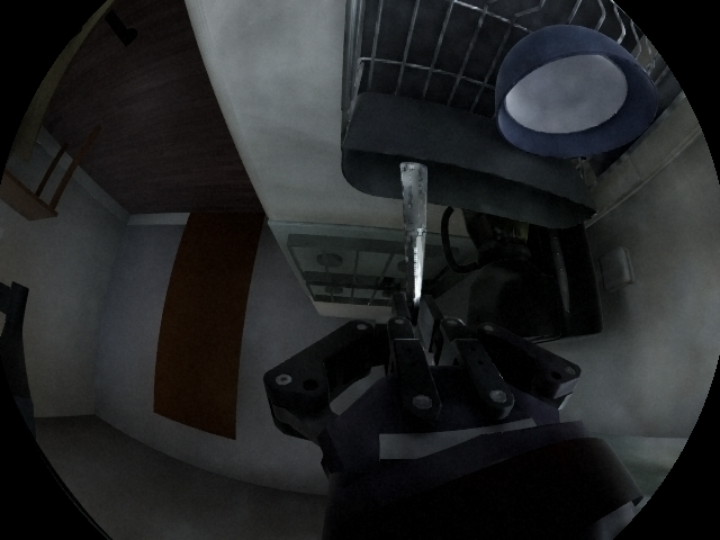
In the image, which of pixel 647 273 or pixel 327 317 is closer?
pixel 647 273

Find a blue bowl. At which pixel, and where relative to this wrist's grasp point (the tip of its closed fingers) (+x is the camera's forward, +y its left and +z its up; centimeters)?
[519,63], offset (-5.3, -8.0, 17.4)

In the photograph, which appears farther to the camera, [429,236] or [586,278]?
[429,236]

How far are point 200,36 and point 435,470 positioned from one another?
0.405m

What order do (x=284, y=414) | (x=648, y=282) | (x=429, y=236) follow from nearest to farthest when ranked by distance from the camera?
(x=284, y=414), (x=648, y=282), (x=429, y=236)

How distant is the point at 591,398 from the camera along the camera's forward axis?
0.276 m

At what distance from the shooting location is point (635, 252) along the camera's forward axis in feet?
0.754

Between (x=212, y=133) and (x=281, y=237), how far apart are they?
1.252m

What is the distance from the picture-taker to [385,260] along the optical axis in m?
0.803

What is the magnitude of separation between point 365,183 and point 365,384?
6.085 feet

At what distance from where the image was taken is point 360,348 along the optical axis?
11.3 cm

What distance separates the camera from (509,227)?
31.2 cm

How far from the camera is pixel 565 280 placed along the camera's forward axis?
255 mm

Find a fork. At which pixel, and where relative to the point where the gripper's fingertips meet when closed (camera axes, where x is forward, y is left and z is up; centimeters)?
(415, 177), offset (-0.2, -0.5, 9.0)

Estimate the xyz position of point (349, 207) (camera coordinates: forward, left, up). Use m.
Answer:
(0.548, 0.023, 0.137)

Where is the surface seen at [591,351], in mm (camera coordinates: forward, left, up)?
(307, -415, -146)

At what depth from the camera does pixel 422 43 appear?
0.186 m

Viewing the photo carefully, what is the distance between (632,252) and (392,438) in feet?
1.519

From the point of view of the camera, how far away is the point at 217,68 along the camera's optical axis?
0.728 ft
